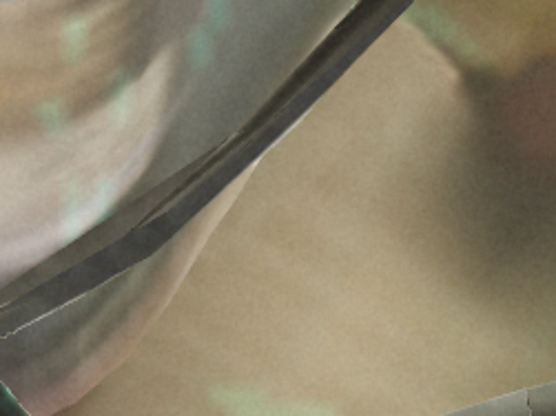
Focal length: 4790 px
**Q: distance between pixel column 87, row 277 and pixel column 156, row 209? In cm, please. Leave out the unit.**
1.5

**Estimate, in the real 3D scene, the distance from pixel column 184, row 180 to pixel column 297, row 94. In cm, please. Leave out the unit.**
2.0

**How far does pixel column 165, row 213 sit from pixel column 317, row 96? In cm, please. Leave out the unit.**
2.9

